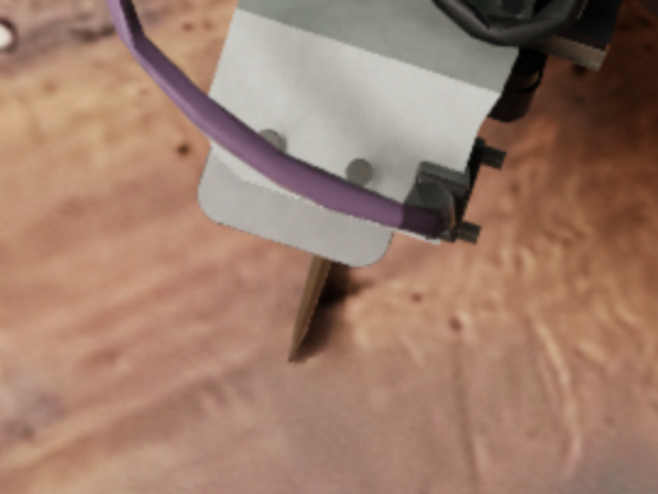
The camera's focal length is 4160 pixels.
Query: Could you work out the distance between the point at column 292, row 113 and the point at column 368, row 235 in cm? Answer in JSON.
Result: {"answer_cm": 3.1}
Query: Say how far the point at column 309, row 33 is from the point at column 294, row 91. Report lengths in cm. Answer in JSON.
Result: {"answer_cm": 1.3}
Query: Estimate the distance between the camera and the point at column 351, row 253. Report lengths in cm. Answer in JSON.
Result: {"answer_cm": 86.8}
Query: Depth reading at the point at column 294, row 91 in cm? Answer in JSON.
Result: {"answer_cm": 85.8}
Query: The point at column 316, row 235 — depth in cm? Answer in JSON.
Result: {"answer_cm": 86.8}
